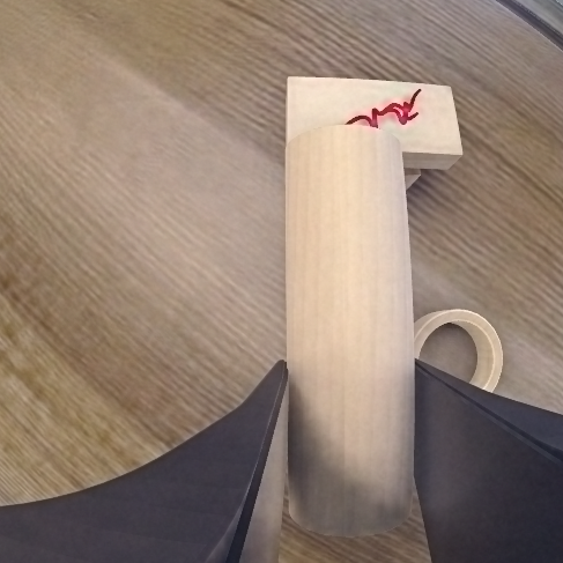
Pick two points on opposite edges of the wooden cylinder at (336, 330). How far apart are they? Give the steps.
Real size: about 2.8 cm
Opposite edges: (286, 331), (413, 330)
Apparent size = sqrt((413 - 286)^2 + (331 - 330)^2) = 127 px
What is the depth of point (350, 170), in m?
0.090
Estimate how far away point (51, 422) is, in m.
0.150
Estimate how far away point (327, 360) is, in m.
0.083
